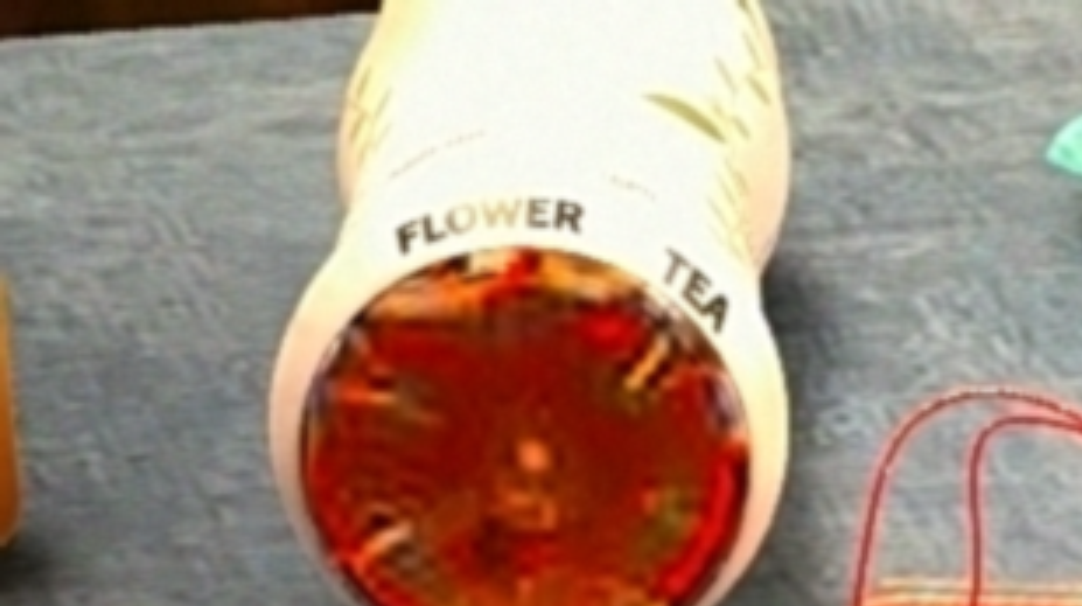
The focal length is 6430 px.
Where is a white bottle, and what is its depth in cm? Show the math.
Position in the image: (576, 317)
Edges: (284, 339), (769, 339)
Apparent size = 769 - 284 = 485 px
Actual size ~ 5.8 cm
Depth = focal length * actual size / apparent size = 6430 * 5.8 / 485 = 76.9 cm
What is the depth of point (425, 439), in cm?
77.2
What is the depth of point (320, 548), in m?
0.776
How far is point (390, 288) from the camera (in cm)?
76.5
